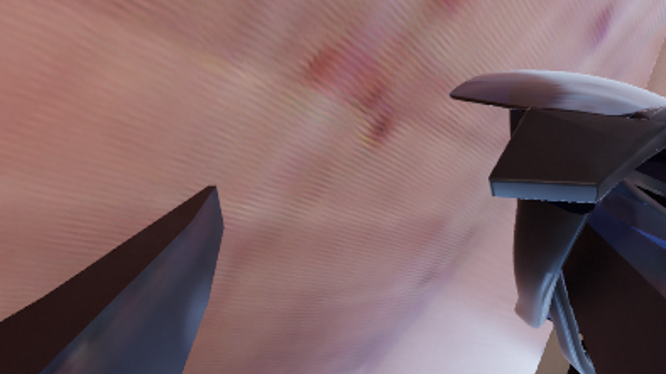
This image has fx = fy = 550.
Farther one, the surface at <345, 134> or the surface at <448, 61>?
The surface at <448, 61>
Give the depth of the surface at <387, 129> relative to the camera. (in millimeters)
243 mm
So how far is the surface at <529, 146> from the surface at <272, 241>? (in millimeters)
150 mm
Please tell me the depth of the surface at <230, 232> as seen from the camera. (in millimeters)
199 mm
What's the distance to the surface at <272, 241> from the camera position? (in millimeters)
217 mm
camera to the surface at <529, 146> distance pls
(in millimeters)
79 mm
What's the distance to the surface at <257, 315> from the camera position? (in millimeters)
228 mm
